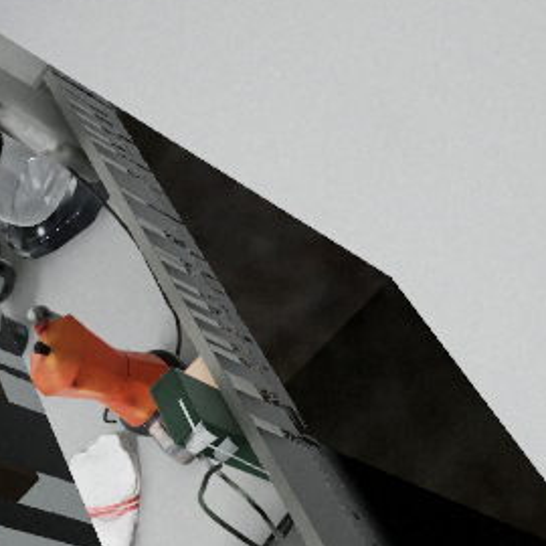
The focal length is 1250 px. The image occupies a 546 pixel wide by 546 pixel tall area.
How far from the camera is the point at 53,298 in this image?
2011mm

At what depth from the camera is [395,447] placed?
2.624 m

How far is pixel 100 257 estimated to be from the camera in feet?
6.467

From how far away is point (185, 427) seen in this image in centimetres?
145.4

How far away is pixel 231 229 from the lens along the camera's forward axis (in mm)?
2493

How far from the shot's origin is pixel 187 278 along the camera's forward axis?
1742mm

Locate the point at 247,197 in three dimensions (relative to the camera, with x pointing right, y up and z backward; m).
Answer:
(-0.050, 0.147, -2.457)

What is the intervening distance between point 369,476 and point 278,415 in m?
0.243

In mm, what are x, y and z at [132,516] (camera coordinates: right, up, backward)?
(-195, -340, -1711)

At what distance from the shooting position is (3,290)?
207.6cm

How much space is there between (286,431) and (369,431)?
1.102 metres

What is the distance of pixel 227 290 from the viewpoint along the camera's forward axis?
8.528 ft
